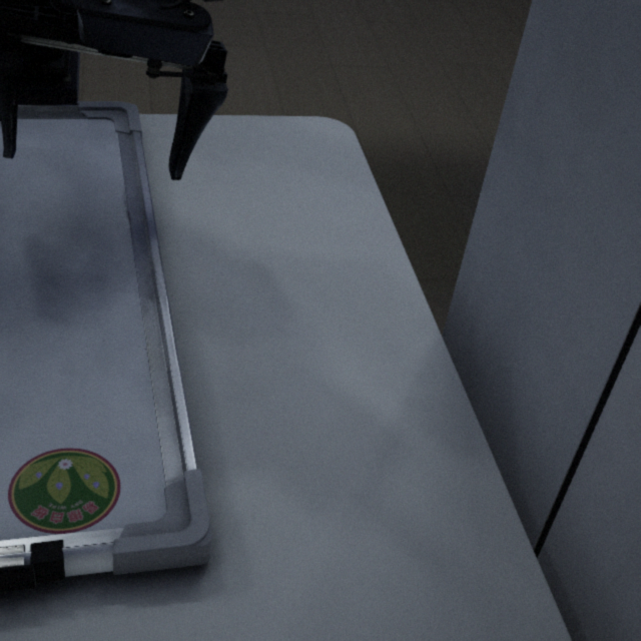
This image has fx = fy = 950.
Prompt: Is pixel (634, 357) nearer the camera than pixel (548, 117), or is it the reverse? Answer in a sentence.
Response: Of pixel (634, 357) and pixel (548, 117), the camera is closer to pixel (634, 357).

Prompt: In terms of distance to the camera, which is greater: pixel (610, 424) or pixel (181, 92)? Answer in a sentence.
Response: From the camera's viewpoint, the farther of pixel (610, 424) and pixel (181, 92) is pixel (181, 92).

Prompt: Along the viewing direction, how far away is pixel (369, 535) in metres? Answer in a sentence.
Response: The distance from the camera to pixel (369, 535) is 0.500 metres.

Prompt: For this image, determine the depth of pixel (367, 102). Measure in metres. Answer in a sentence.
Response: Pixel (367, 102) lies at roughly 2.539 metres from the camera.

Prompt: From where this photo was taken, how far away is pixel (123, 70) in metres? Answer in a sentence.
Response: The camera depth at pixel (123, 70) is 2.512 metres.

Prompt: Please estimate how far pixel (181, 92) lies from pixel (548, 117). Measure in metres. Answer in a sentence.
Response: As the crow flies, pixel (181, 92) to pixel (548, 117) is 0.258 metres.

